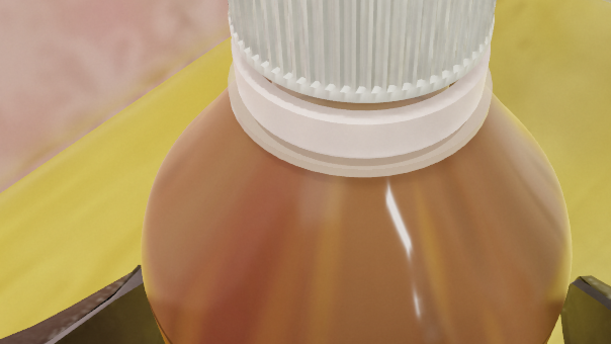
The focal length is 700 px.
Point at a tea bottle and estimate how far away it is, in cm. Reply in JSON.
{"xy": [274, 288], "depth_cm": 8.2}
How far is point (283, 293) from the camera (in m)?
0.081
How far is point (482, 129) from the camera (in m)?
0.085
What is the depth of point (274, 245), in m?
0.081
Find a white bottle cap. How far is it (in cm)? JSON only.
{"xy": [338, 24], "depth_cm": 6.3}
